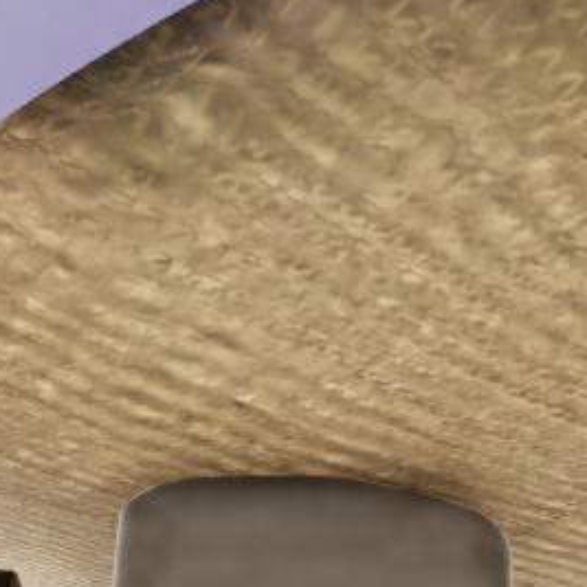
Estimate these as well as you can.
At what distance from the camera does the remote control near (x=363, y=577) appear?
7.3cm
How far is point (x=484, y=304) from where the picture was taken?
6.2cm
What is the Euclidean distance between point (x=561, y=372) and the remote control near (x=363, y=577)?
3.0cm
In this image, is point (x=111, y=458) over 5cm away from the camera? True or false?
True
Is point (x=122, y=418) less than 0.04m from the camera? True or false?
False
